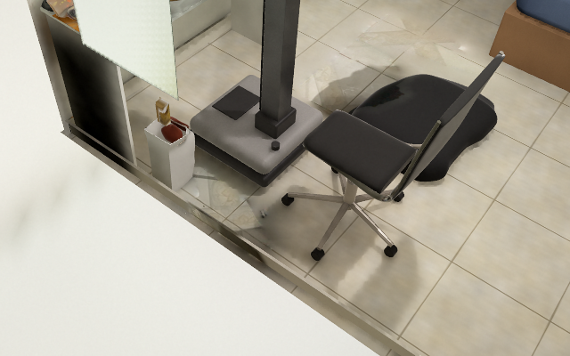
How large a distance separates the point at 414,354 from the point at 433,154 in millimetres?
745

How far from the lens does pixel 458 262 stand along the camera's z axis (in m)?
2.67

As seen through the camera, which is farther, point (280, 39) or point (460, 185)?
point (460, 185)

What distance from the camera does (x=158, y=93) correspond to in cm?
327.4

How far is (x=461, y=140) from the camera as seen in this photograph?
3.02m

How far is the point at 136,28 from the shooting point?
212.3 cm

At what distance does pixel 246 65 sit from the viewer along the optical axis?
3469 mm

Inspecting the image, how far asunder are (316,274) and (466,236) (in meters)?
0.72

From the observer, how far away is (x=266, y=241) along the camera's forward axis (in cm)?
268.5

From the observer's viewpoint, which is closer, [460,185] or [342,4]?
[460,185]

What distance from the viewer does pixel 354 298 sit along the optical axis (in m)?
2.52

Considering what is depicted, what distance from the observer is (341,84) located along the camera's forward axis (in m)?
3.41

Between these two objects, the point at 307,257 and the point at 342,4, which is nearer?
the point at 307,257

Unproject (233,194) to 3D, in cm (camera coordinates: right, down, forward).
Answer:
(-23.5, 7.6, 284.8)

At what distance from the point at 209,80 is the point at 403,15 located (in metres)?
1.36

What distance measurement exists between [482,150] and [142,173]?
5.516ft

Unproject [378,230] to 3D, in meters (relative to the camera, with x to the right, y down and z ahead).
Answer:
(0.402, 0.223, 2.654)
